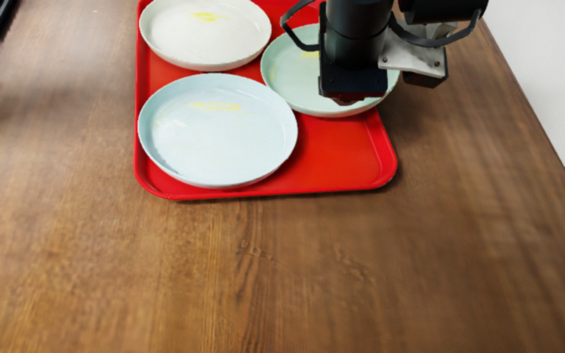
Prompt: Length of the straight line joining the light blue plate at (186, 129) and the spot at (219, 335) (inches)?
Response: It's about 10.2 inches.

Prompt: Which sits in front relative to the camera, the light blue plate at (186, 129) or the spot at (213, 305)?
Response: The spot at (213, 305), by the look of it.

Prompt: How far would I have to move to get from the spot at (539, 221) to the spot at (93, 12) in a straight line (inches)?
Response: Best guess: 26.2 inches.

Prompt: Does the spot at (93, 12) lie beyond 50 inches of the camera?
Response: nope

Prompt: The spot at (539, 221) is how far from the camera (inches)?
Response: Looks like 23.5 inches.

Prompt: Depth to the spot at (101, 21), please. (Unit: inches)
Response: Close to 29.5 inches.

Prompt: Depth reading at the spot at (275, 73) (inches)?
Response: About 27.9 inches from the camera.

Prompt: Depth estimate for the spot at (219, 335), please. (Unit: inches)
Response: Close to 18.3 inches.

